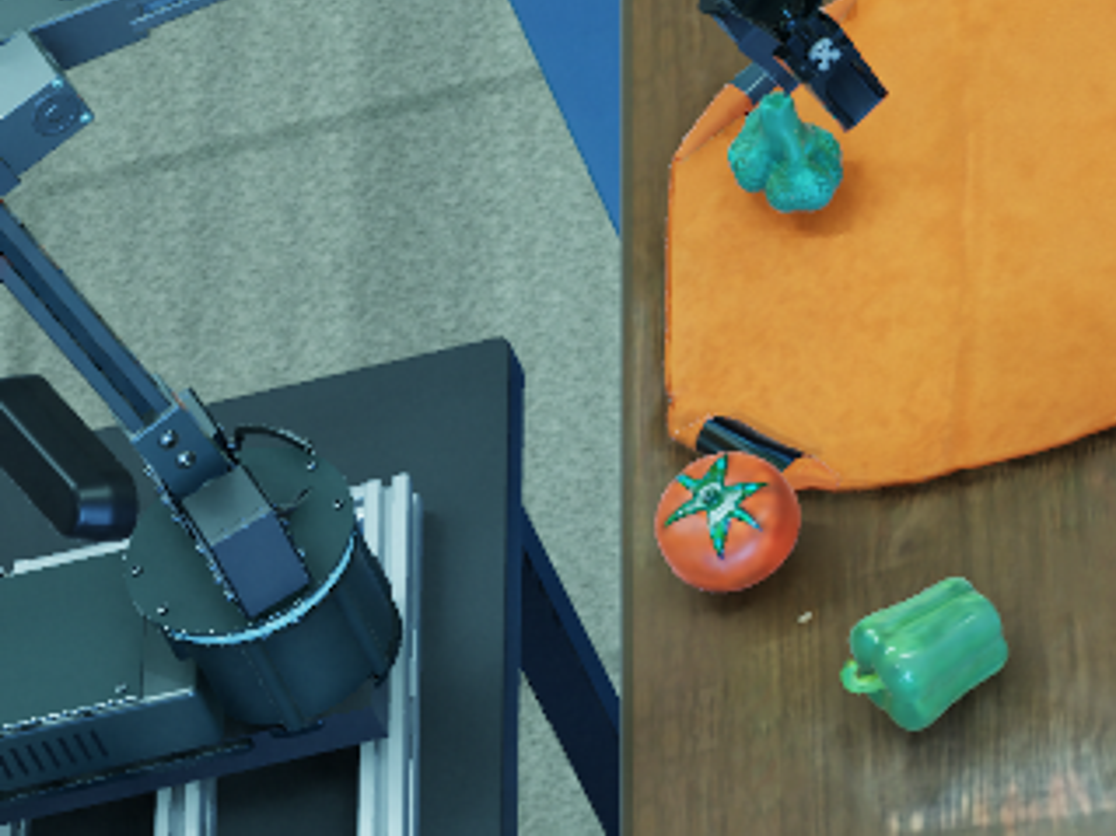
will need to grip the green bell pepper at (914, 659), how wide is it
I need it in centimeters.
6 cm.
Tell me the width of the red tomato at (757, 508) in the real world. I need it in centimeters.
6 cm.
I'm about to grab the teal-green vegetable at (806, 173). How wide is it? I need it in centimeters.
4 cm.
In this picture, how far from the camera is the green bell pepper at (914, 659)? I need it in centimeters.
270 cm.
